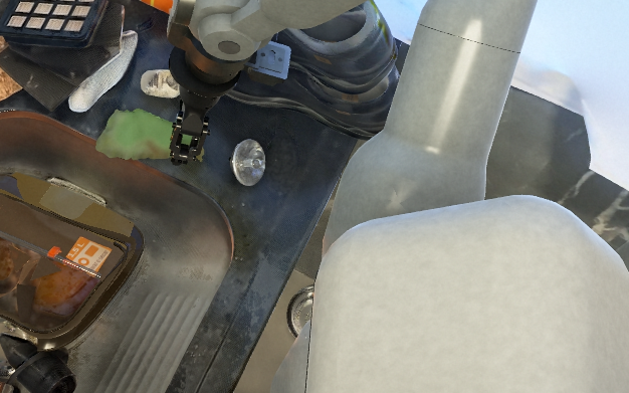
How far off is the brown translucent container located at (24,233) from whoever took this picture?
About 143 cm
From the camera, how far is the sink strainer located at (250,160)?
About 137 cm
What depth would a depth sensor at the camera report for the green crumpled sheet located at (122,127)?
About 137 cm
What depth would a depth sensor at the camera report for the spot at pixel (498,344)?
About 49 cm
